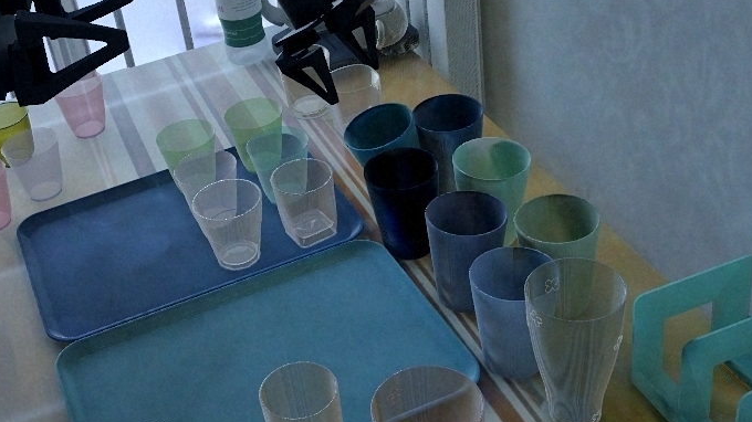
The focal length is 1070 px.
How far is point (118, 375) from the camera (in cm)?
108.6
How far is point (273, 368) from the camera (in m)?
1.06
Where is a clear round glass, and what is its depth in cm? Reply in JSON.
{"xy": [231, 222], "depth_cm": 113.8}
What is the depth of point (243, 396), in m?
1.03
